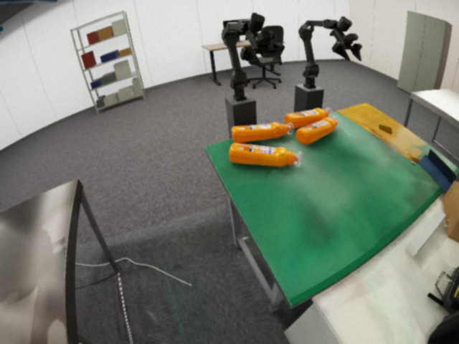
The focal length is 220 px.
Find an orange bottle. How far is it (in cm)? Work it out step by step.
Pixel: (268, 155)
Endpoints: (228, 152), (293, 158)
Apparent size = √((293 − 228)² + (158 − 152)²) = 65 px
Actual size ≈ 26.6 cm
Depth = focal length × actual size ÷ apparent size = 220 × 26.6 ÷ 65 = 90.0 cm
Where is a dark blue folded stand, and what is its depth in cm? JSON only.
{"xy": [444, 176], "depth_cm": 67.2}
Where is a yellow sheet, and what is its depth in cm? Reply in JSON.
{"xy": [383, 129], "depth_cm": 92.3}
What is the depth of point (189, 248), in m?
1.454
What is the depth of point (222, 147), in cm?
103.6
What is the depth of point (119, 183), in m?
2.051
